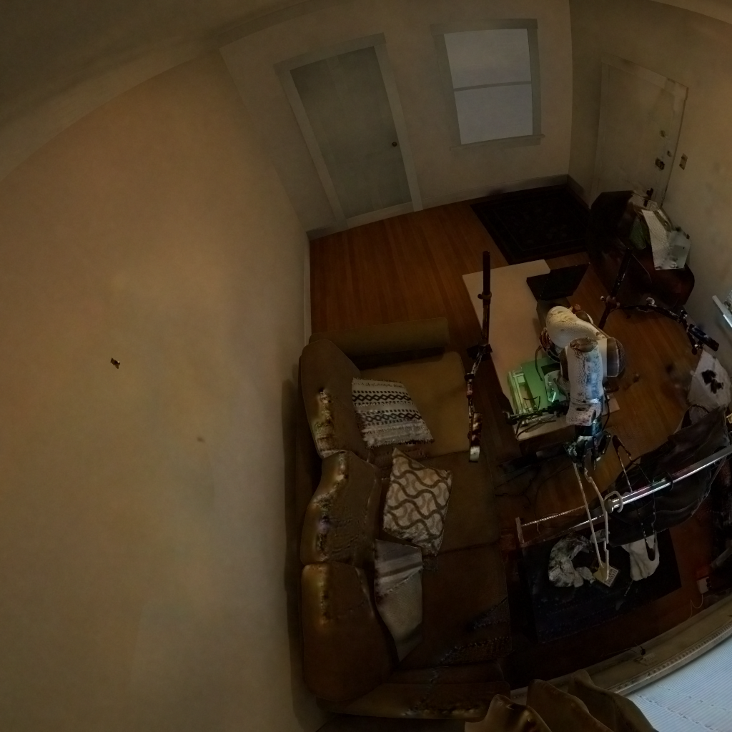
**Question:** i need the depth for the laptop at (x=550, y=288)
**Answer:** 6.3 feet

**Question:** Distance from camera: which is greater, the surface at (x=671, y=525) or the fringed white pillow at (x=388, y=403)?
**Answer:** the fringed white pillow at (x=388, y=403)

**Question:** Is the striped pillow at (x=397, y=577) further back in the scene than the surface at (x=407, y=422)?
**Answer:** no

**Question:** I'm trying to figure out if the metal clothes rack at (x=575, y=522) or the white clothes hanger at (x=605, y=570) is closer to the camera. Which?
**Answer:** the white clothes hanger

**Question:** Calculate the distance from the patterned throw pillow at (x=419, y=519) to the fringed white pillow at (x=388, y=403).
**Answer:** 2.2 feet

